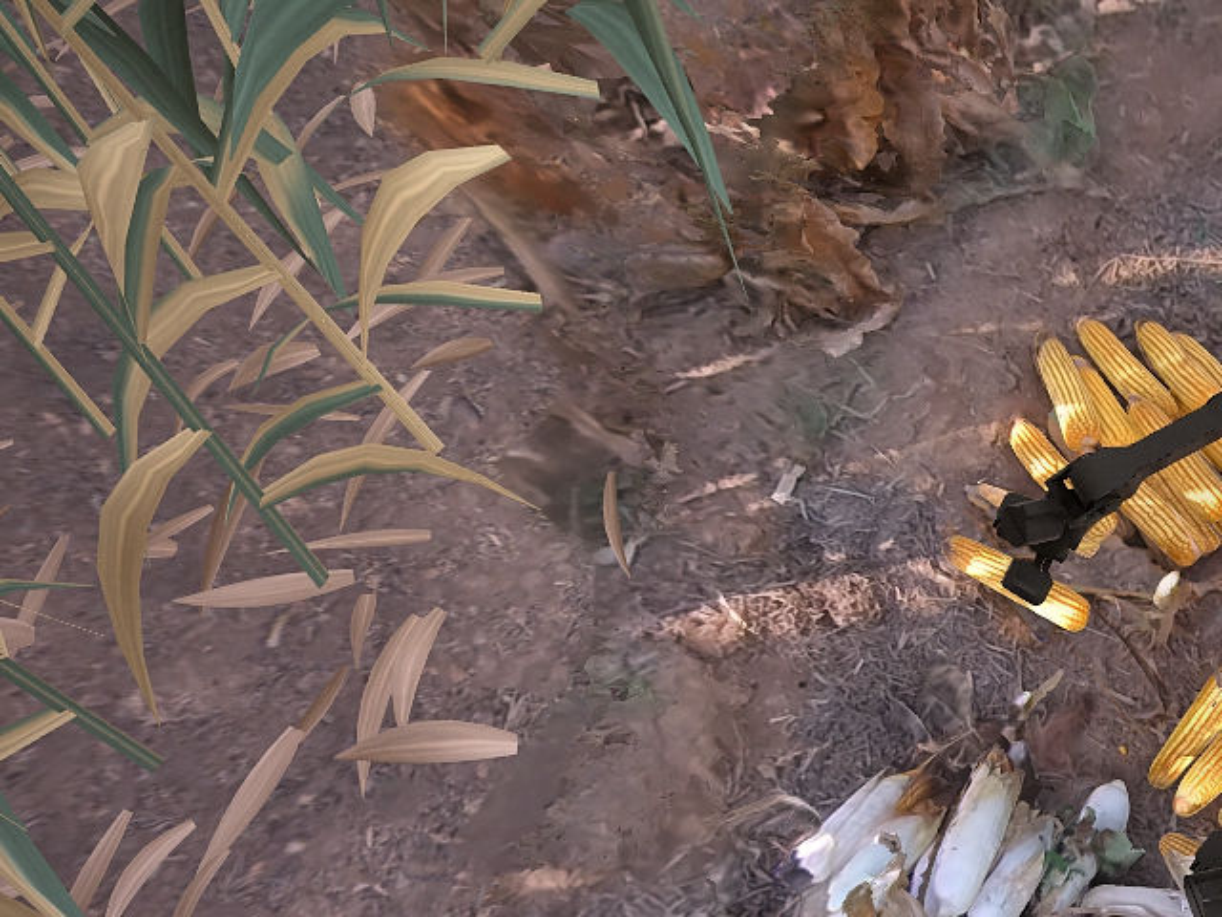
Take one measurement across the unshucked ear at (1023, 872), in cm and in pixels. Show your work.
Physical size ~ 6.5 cm
Endpoints: (994, 858), (1040, 881)
Size in the image = sqrt((1040 - 994)**2 + (881 - 858)**2) = 51 px
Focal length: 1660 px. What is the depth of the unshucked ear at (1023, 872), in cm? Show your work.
Distance from the camera = focal length * physical size / size in the image = 1660 * 6.5 / 51 = 211.6 cm
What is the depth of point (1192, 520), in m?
2.454
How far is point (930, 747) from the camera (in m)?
2.328
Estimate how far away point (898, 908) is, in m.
2.111
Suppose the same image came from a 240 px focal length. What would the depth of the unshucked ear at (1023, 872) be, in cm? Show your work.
Distance from the camera = focal length * physical size / size in the image = 240 * 6.5 / 51 = 30.6 cm
